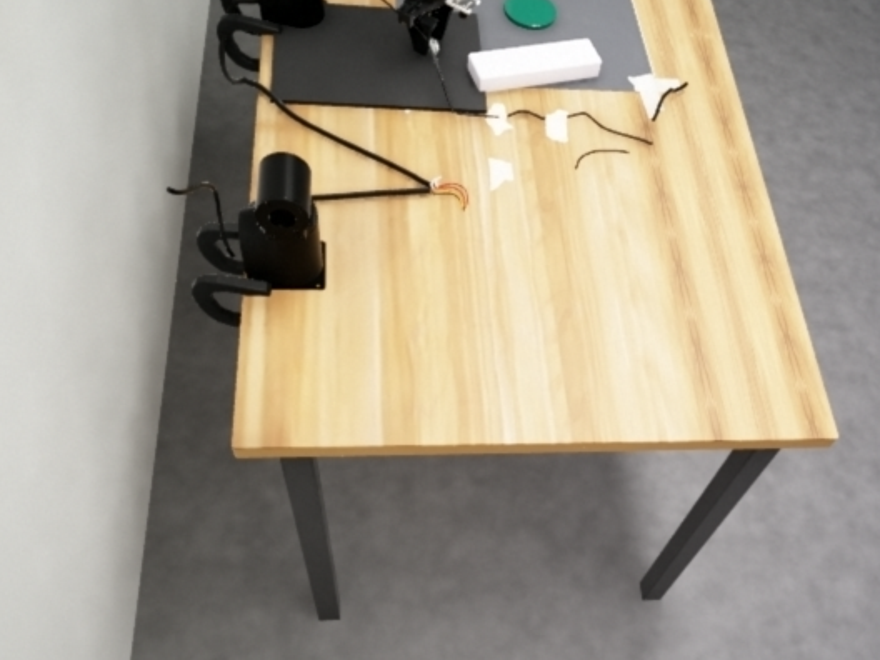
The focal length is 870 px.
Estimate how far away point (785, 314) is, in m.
1.206
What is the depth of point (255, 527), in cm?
170.5
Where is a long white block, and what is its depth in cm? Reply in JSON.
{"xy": [504, 77], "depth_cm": 130.6}
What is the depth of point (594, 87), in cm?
136.6
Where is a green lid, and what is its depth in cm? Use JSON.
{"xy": [542, 12], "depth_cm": 142.1}
